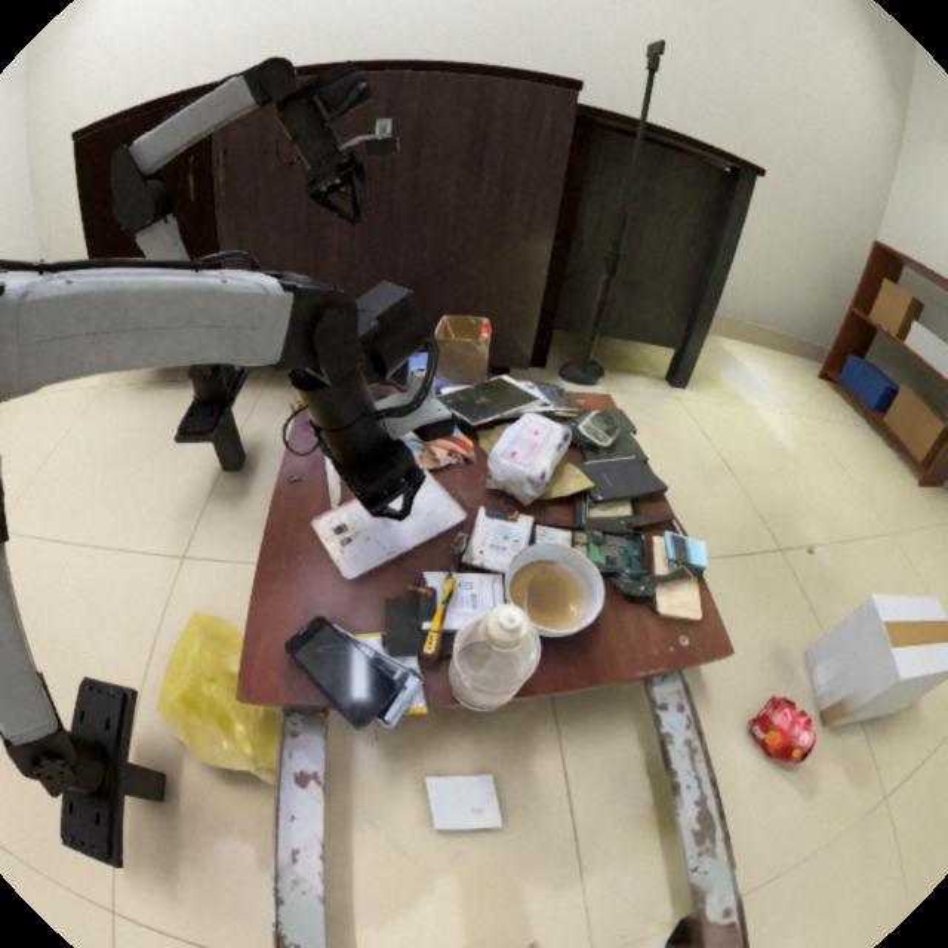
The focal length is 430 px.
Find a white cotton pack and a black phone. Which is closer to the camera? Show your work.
White cotton pack: at (533, 462), depth ≈ 55.9 cm
Black phone: at (359, 704), depth ≈ 35.1 cm
Comparison: 35.1 < 55.9
Answer: black phone
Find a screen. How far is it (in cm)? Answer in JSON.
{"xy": [505, 393], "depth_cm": 73.0}
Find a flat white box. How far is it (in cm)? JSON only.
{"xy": [451, 796], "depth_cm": 40.0}
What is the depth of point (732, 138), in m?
1.116
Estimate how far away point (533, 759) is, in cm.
45.8
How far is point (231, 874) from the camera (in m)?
0.283
